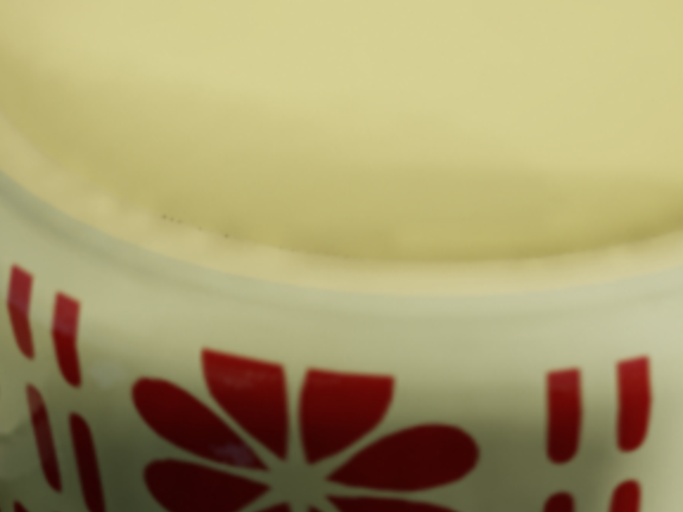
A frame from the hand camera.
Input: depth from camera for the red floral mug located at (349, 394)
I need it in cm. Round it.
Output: It's about 8 cm away.
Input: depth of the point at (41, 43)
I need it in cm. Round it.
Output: About 11 cm from the camera.
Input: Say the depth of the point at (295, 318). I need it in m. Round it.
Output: I'd estimate 0.08 m.
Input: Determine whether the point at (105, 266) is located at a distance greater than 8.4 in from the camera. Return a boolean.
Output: false
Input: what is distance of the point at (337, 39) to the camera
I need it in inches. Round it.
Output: Its depth is about 4 in.
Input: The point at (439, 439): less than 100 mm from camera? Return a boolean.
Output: true
